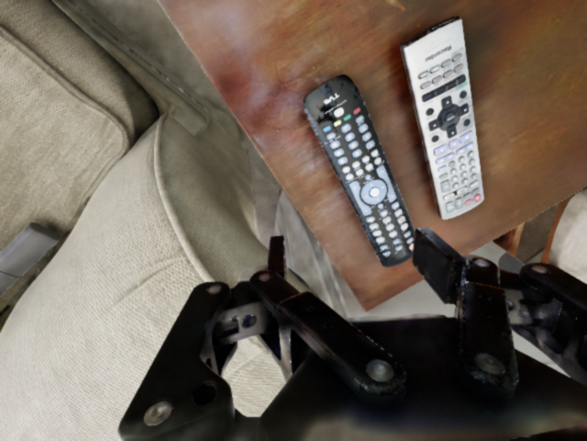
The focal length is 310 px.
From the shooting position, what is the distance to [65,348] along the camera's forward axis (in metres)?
0.266

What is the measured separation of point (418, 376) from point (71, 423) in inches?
12.07

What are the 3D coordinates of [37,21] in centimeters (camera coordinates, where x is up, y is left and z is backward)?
(23.1, 29.8, -36.4)

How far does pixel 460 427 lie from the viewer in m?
0.065

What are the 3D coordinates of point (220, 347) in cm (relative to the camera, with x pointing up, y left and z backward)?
(-4.7, 2.7, -11.6)

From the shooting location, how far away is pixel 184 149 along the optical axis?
425mm

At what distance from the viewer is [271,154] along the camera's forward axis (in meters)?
0.299

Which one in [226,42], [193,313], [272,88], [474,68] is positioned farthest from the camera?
[474,68]

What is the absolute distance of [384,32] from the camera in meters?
0.269

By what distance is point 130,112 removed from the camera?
408 millimetres

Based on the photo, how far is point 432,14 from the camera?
0.882ft

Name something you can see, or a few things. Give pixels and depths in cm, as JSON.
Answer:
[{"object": "grey bar", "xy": [33, 237], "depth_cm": 41.6}, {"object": "silver remote", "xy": [437, 78], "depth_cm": 26.7}, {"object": "black remote", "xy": [370, 164], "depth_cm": 28.7}]

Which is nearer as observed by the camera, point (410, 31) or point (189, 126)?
point (410, 31)

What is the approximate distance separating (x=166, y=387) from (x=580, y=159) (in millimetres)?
475

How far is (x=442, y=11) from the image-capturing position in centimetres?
26.9

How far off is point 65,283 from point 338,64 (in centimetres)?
32.1

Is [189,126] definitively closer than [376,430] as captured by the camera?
No

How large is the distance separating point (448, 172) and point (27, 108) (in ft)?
1.561
